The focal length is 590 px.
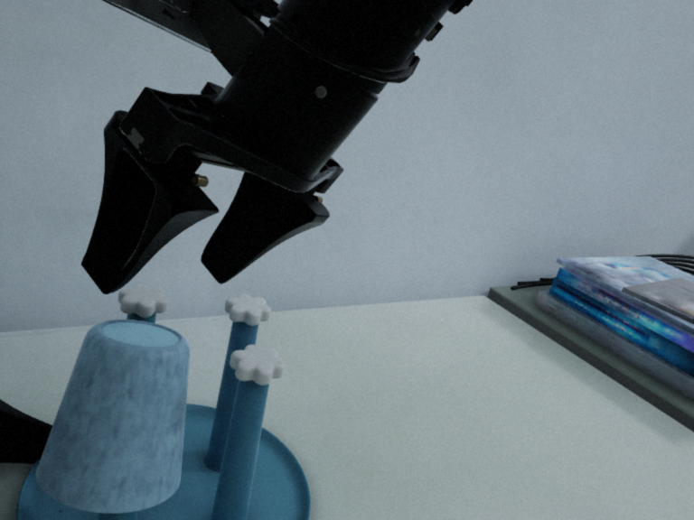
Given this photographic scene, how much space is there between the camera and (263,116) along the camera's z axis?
0.24 meters

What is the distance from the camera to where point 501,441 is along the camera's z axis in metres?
0.54

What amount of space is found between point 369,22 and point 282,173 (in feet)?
0.23

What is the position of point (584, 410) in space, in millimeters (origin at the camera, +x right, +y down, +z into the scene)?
(253, 160, 624)

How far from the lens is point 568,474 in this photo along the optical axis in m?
0.52

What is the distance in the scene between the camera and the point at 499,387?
0.63 m

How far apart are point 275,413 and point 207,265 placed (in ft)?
0.69

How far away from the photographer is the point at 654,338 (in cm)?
70.8

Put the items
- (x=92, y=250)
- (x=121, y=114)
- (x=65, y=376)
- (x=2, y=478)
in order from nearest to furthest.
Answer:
(x=121, y=114)
(x=92, y=250)
(x=2, y=478)
(x=65, y=376)

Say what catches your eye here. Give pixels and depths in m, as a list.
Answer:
- blue-purple book (630, 311): 0.729 m
- marbled rectangular slab (589, 268): 0.814 m
- light blue cup (126, 466): 0.296 m

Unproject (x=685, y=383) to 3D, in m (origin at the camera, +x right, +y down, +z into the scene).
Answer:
(0.388, 0.142, 0.672)

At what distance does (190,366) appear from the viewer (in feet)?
1.78

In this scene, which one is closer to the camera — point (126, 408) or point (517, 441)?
point (126, 408)

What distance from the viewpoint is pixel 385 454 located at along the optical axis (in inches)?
19.14

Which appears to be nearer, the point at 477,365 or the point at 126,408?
the point at 126,408

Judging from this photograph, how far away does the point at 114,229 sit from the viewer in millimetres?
254

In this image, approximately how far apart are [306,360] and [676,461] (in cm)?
37.5

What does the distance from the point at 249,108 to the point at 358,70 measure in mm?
48
